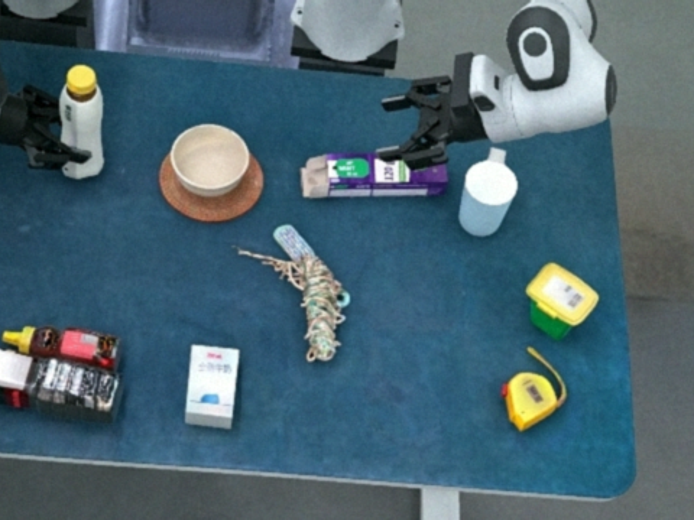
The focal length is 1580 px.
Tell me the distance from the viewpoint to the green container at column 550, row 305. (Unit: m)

Somewhere near 2.28 meters.

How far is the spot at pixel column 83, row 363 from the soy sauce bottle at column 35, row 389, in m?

Close to 0.08 meters.

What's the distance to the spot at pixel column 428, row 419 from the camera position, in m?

Close to 2.26 meters.

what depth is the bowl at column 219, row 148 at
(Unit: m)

Roughly 2.43 meters.

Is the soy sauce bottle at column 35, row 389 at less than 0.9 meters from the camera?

no

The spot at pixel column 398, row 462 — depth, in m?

I'd say 2.22 meters.

